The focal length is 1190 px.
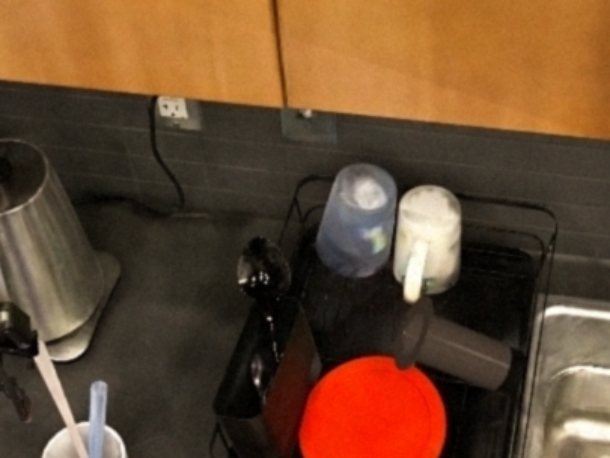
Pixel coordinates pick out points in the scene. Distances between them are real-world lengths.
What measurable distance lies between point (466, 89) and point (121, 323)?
0.690 metres

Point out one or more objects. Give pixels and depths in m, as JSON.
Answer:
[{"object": "red bowl", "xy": [399, 439], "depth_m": 1.239}, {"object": "dark flanged container", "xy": [482, 356], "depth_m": 1.253}, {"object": "white utensil", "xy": [51, 386], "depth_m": 1.219}, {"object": "white cup", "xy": [419, 241], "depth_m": 1.326}, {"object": "blue cup", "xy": [366, 207], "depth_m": 1.311}]

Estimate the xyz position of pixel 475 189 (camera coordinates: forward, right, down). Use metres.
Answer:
(1.415, 0.202, -0.048)

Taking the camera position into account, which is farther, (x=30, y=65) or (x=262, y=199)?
(x=262, y=199)

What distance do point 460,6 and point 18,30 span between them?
35.3cm

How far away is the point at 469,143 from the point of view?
4.458 feet

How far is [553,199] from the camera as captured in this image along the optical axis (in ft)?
4.597

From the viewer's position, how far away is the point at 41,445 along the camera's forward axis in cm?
134.6

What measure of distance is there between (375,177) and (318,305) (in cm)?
18.4

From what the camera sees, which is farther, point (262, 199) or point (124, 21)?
point (262, 199)

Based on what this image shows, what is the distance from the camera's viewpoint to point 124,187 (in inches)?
61.11

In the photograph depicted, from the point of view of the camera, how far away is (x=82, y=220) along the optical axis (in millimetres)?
1558

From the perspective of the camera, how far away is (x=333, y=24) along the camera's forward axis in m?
0.869

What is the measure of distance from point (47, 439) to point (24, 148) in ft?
1.081

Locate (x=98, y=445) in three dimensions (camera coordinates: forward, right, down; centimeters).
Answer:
(123.9, -21.4, 22.4)

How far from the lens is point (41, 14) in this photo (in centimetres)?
92.0

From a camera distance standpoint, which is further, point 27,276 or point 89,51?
point 27,276

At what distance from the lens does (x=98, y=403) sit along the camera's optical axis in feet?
4.027
